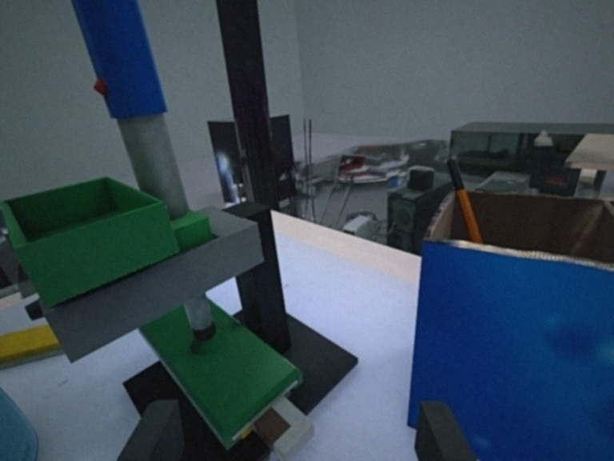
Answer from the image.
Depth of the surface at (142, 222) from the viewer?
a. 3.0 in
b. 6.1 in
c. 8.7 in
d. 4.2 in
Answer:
b.
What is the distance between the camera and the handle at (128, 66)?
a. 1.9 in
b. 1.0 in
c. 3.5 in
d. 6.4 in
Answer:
d.
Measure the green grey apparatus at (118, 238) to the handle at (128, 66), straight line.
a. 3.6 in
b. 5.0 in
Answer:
a.
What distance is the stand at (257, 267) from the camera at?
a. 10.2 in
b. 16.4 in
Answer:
a.
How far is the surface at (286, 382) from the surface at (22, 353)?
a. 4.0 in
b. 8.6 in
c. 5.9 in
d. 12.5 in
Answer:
d.
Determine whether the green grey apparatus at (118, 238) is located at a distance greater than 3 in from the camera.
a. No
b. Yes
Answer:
b.
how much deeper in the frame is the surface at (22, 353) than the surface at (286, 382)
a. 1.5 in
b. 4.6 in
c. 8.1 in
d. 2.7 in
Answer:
b.
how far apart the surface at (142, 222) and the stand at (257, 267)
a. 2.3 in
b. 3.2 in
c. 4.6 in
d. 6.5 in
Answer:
c.
